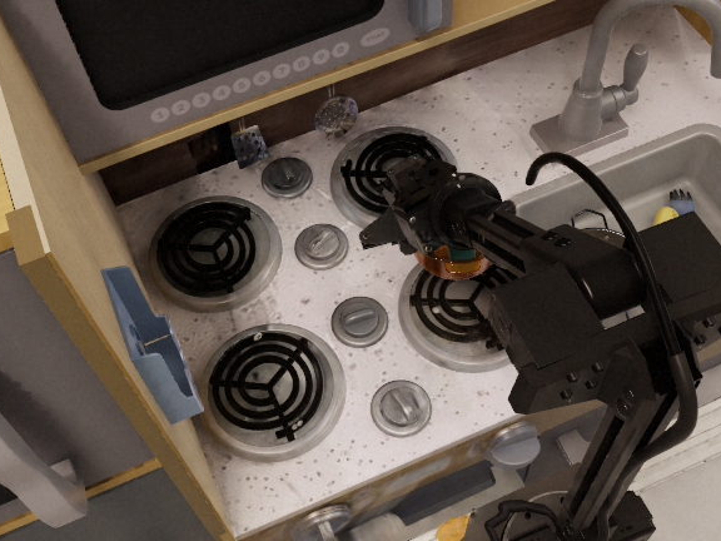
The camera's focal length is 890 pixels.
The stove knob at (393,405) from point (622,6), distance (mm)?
~403 millimetres
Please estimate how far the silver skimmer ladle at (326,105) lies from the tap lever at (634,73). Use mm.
~306 millimetres
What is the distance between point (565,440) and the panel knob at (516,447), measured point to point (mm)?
~104 millimetres
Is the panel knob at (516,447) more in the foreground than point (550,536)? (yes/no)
no
